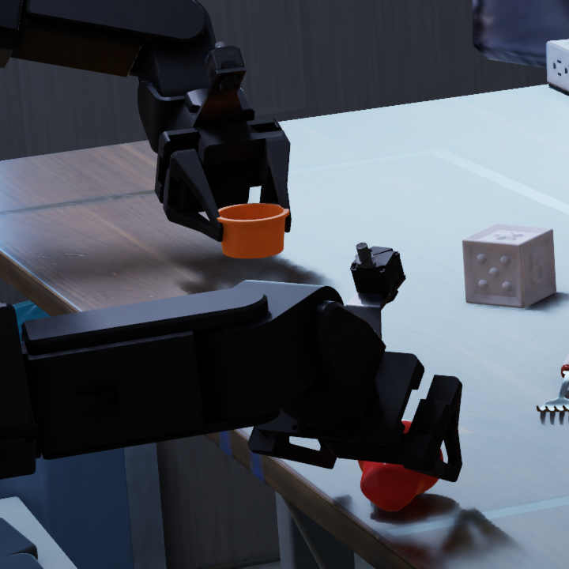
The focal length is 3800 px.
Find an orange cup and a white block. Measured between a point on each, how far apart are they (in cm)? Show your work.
Orange cup: pixel (243, 236), depth ≈ 302.8 cm
White block: pixel (514, 252), depth ≈ 298.0 cm
Difference across the image ≈ 21.6 cm
Depth difference = 302.8 − 298.0 = 4.8 cm
Straight-line distance = √(difference across the image² + depth difference²) = √(21.6² + 4.8²) = 22.1 cm
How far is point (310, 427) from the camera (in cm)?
244.3
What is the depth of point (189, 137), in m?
3.085
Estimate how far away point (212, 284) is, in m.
3.117
